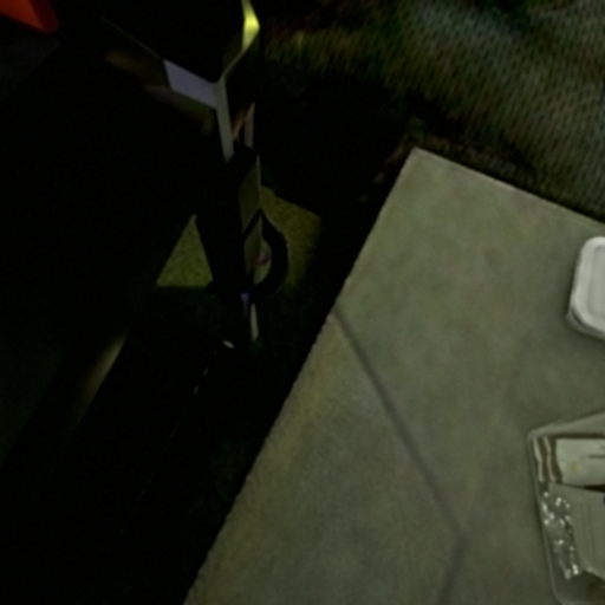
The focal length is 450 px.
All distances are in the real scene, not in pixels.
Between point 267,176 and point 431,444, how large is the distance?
0.666 metres

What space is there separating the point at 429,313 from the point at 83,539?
690 millimetres

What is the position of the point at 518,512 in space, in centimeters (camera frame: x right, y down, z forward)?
(18.5, 18.0, 38.9)

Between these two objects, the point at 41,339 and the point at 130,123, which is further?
the point at 130,123

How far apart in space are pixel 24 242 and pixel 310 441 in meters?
0.326

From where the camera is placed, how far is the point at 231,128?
6.33 inches

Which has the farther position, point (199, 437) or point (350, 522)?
point (199, 437)

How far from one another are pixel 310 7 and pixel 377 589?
71.1 centimetres

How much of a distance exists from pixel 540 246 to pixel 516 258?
33mm

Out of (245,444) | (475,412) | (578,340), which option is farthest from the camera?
(245,444)

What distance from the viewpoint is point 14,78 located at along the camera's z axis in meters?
0.124

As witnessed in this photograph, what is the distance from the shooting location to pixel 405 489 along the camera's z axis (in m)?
0.391

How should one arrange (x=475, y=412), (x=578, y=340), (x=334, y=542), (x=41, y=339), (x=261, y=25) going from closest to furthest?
(x=41, y=339) → (x=261, y=25) → (x=334, y=542) → (x=475, y=412) → (x=578, y=340)

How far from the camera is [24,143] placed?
0.132 metres

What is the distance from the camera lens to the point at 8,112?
12.4 cm

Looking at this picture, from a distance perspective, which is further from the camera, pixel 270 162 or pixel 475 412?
pixel 270 162

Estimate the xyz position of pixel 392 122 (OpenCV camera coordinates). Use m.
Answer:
(0.125, -0.249, 0.626)

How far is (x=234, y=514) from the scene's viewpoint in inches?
14.84

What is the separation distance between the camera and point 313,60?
631 millimetres

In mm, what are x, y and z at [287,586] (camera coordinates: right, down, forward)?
(-12, 225, 359)

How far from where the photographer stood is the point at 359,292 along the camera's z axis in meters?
0.461

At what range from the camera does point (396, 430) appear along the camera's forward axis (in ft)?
1.346

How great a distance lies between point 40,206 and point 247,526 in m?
0.329
